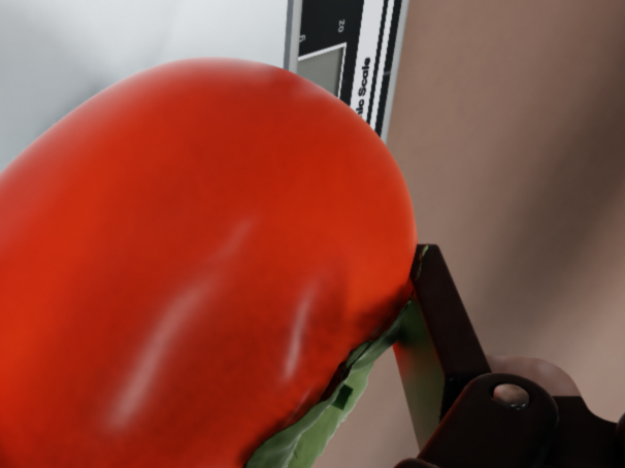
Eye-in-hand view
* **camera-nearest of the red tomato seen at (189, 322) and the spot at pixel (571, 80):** the red tomato seen at (189, 322)
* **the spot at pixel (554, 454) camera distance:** 12.6 cm
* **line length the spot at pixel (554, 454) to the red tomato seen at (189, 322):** 4.8 cm
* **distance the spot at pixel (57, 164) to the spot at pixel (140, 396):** 3.6 cm
